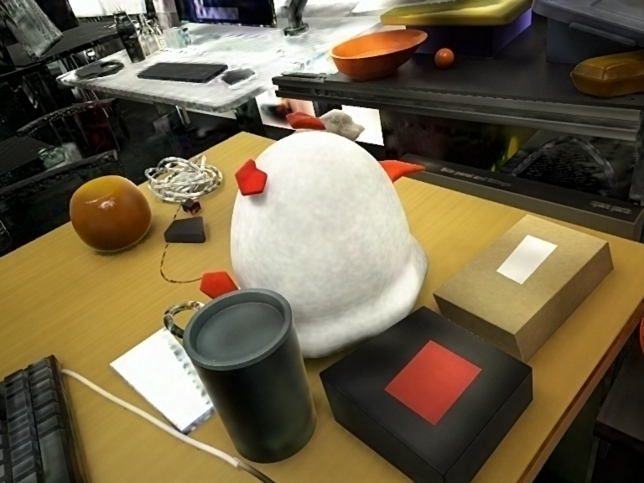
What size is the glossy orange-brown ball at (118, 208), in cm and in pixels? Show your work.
True span ≈ 10.5 cm
Edges: (75, 230), (144, 196)
Span in the image = √((144 − 75)² + (230 − 196)²) = 77 px
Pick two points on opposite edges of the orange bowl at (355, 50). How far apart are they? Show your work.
True span ≈ 16.2 cm
Edges: (335, 65), (421, 43)
Span in the image = √((421 − 335)² + (65 − 43)²) = 89 px
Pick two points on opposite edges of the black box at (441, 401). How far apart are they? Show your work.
True span ≈ 12.4 cm
Edges: (364, 343), (498, 444)
Span in the image = √((498 − 364)² + (444 − 343)²) = 168 px
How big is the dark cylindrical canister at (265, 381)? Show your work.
True span ≈ 14.1 cm
Edges: (217, 297), (303, 447)
Span in the image = √((303 − 217)² + (447 − 297)²) = 173 px
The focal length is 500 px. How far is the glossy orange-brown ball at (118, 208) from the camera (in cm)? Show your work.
Distance = focal length × true span ÷ span in the image = 500 × 10.5 ÷ 77 = 68.2 cm
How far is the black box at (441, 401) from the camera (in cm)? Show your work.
Distance = focal length × true span ÷ span in the image = 500 × 12.4 ÷ 168 = 36.9 cm
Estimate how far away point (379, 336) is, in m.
0.41
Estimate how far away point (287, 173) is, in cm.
38.4
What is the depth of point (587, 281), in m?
0.47
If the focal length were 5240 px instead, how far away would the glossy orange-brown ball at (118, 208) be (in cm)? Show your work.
Distance = focal length × true span ÷ span in the image = 5240 × 10.5 ÷ 77 = 714.5 cm
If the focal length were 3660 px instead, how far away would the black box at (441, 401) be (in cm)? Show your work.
Distance = focal length × true span ÷ span in the image = 3660 × 12.4 ÷ 168 = 270.1 cm
